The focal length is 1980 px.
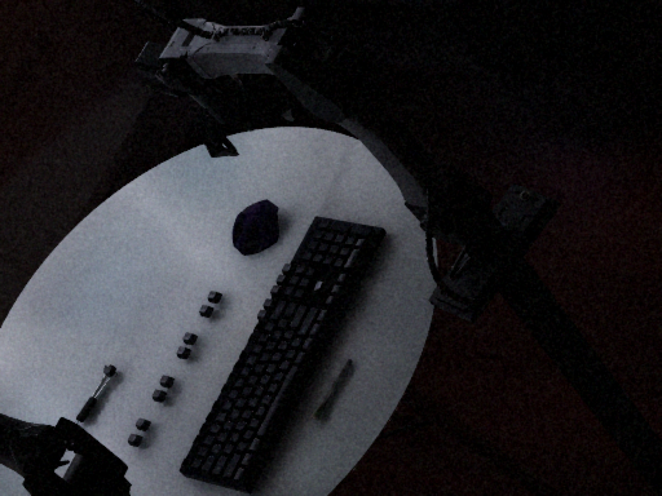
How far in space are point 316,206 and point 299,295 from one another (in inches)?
7.48

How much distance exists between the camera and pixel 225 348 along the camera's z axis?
2906 mm

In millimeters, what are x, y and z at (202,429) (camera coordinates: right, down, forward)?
(-183, 258, 2804)

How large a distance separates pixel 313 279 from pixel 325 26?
524 mm

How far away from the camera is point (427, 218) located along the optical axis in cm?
261.3

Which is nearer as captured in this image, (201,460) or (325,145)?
(201,460)

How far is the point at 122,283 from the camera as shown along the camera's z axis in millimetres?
3103

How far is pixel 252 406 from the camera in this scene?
109.09 inches

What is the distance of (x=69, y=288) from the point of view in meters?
3.159

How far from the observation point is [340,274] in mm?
2854

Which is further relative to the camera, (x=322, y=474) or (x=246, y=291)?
(x=246, y=291)

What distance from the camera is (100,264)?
315.6 centimetres

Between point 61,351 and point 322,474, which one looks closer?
point 322,474

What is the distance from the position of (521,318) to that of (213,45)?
0.626 metres

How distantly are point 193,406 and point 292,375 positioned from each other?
0.606ft

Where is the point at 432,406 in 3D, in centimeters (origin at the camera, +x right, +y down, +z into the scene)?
(15.8, 24.7, 307.7)

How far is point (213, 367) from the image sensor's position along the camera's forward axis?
289.4 centimetres

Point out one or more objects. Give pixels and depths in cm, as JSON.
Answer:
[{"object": "black keyboard", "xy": [257, 420], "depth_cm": 275.3}, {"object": "dark purple cloth", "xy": [255, 221], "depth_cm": 299.0}, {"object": "keycap puller", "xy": [83, 417], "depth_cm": 295.5}, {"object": "small brush", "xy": [327, 398], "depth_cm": 273.9}]
